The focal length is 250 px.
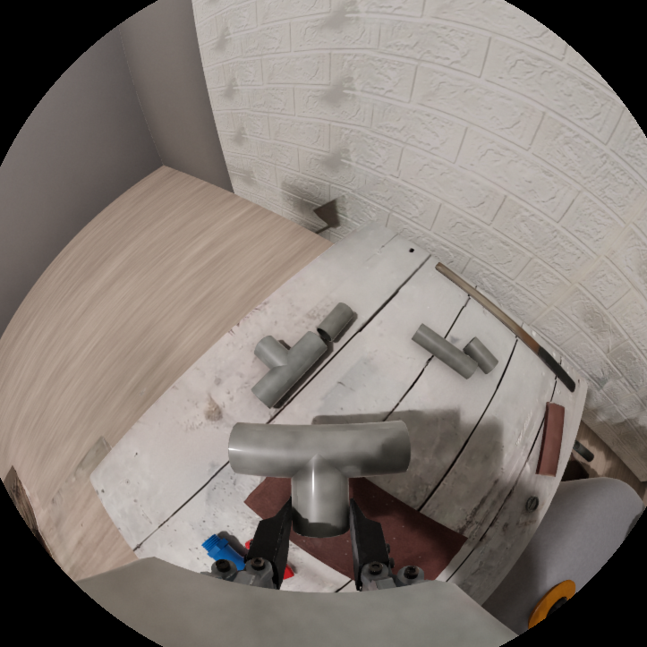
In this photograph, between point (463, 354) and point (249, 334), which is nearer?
point (463, 354)

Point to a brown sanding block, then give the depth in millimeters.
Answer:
(549, 445), 187 millimeters

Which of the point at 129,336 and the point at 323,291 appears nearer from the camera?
the point at 323,291

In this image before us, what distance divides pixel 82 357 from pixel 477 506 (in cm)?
98.6

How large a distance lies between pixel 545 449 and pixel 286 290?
0.373 metres

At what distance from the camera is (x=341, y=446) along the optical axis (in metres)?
0.117

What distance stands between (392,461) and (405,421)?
0.123 meters

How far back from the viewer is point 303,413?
23.3 cm

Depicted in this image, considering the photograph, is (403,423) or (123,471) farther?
(123,471)

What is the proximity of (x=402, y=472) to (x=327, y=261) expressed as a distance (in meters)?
0.262

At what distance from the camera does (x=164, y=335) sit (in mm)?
565

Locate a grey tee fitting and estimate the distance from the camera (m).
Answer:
[324,484], 0.109 m

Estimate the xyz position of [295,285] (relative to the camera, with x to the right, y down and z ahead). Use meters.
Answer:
(-0.034, -0.046, 0.302)

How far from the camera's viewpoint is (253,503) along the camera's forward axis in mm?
190

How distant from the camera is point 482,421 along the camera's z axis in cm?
21.9

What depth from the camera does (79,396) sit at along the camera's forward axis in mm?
474

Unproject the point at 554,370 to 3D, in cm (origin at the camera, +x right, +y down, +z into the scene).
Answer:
(31.1, 6.4, 23.4)

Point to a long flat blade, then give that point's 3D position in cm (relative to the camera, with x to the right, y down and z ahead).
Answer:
(506, 319), at (24.3, -0.6, 27.3)

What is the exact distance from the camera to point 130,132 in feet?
2.544

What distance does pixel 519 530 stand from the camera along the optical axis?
15.1cm
